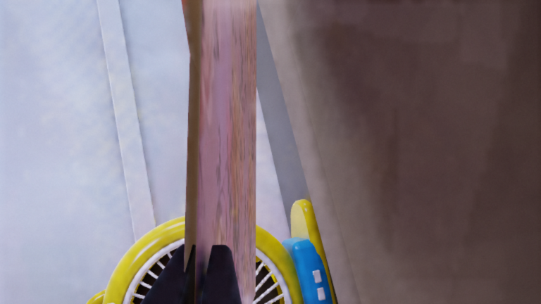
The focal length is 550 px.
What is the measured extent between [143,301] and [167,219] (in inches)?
26.96

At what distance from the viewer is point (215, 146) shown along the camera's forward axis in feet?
0.434

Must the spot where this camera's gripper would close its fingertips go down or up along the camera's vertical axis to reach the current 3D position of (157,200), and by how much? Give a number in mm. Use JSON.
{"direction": "down", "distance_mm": 45}

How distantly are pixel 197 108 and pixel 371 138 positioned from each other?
0.294m

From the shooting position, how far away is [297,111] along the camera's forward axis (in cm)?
56.3

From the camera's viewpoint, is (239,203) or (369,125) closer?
(239,203)

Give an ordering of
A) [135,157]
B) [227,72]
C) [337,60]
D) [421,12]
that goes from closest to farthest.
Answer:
[227,72]
[421,12]
[337,60]
[135,157]

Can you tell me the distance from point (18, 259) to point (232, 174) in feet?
2.051

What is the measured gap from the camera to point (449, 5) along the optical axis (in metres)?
0.272

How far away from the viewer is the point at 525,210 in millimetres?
248

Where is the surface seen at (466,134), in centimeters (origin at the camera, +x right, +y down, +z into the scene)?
(10.0, -0.9, 28.0)

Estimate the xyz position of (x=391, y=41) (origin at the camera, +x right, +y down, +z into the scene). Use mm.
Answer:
(74, -68, 338)

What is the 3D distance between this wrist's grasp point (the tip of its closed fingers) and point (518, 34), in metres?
0.181

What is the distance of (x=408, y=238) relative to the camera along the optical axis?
0.369 metres

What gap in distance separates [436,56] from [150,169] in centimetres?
54.2

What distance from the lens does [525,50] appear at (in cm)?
22.8

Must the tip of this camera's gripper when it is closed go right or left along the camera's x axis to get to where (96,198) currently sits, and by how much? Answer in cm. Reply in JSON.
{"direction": "left", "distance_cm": 22.3}

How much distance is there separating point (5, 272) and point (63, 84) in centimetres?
26.0

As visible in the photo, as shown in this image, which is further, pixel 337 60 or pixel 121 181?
pixel 121 181

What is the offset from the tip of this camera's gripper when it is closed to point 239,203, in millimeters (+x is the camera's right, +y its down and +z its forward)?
(0, -1, 115)

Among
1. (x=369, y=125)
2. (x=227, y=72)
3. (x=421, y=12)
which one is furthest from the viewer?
(x=369, y=125)

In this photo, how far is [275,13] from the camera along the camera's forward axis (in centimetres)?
57.1

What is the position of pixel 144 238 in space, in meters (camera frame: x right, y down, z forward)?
(-0.142, 0.098, 0.619)

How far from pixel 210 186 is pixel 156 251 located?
1.676ft

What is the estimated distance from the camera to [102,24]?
0.764m

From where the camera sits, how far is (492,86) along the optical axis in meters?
0.253

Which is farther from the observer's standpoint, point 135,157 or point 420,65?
point 135,157
